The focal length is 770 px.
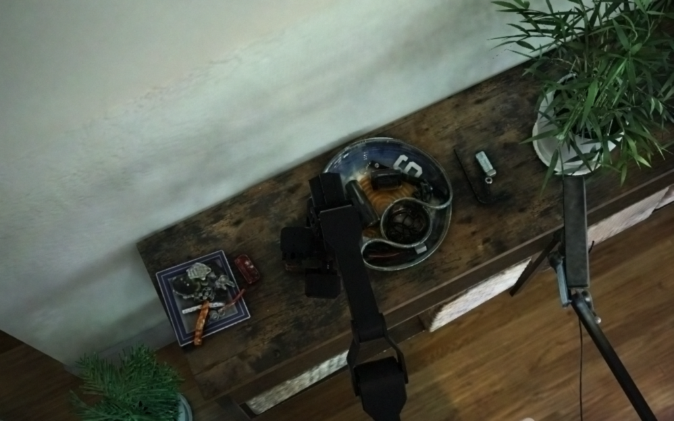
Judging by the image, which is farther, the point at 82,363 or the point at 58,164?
the point at 82,363

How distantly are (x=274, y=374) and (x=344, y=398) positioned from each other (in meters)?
0.447

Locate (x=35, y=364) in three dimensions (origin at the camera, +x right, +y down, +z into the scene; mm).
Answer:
(-867, 443, 2221)

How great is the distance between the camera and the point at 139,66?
106.3cm

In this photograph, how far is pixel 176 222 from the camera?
1570 mm

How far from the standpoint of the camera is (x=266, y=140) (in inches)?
56.79

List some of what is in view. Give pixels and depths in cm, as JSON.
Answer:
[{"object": "green plant", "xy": [574, 124], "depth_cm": 143.5}, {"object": "potted pine", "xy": [158, 398], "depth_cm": 183.2}, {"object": "coiled dark cable", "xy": [413, 212], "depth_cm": 154.8}]

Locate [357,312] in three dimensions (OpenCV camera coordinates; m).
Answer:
(0.031, 0.152, 1.147)

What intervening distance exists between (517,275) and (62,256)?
3.877 ft

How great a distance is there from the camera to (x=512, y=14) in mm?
1476

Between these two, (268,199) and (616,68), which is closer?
(616,68)

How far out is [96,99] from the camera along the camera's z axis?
1.082m

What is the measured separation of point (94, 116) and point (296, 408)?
1.295 meters

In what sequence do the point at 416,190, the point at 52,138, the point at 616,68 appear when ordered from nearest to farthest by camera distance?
1. the point at 52,138
2. the point at 616,68
3. the point at 416,190

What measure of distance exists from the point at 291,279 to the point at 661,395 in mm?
1280

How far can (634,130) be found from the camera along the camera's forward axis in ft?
4.283

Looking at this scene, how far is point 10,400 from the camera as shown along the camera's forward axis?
7.165 ft

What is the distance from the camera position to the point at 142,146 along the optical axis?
1250 mm
